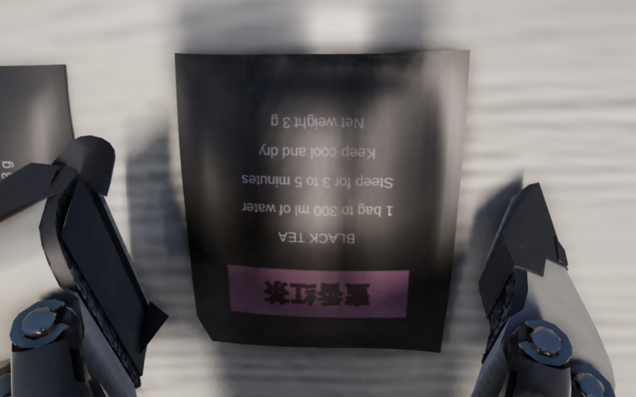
In camera coordinates, the surface at [373, 195] has a depth of 13 centimeters.
The z-distance from the camera to the pink label black packet at [315, 198] is 13 centimeters.
In this photo, of the surface at [592, 150] and the surface at [122, 350], the one closer to the camera is the surface at [122, 350].
The distance between the camera and the surface at [386, 135] comes out to 13 centimeters.
The distance from the surface at [373, 195] to the surface at [592, 150] is 6 centimeters.
